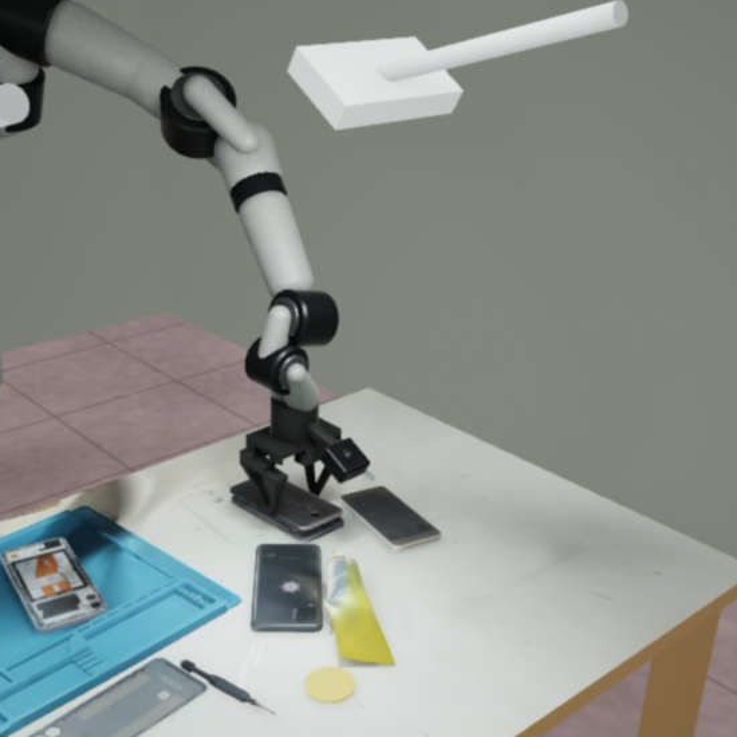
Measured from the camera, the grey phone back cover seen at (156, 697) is 99.9 centimeters away.
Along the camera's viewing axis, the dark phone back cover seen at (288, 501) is 130.7 centimeters out.
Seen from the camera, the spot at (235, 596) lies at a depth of 115.3 centimeters.
